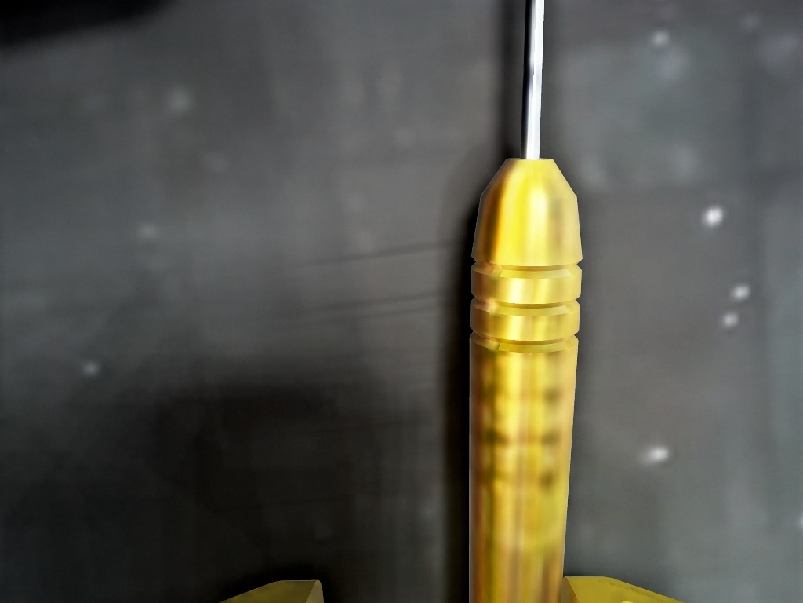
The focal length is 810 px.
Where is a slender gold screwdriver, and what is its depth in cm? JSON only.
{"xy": [533, 281], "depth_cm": 7.4}
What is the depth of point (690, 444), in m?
0.09
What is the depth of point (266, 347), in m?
0.09
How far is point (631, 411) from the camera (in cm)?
8.9
